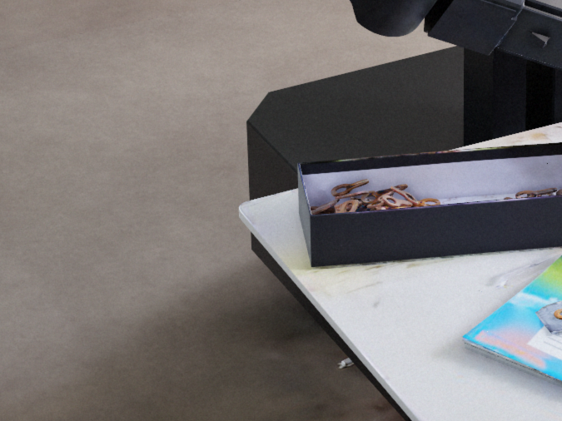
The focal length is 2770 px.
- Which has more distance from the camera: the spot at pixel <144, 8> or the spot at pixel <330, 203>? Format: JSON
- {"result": "spot at pixel <144, 8>"}
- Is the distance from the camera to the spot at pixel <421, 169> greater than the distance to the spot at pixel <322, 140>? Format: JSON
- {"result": false}
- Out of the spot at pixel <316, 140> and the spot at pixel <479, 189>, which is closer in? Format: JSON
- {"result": "spot at pixel <479, 189>"}
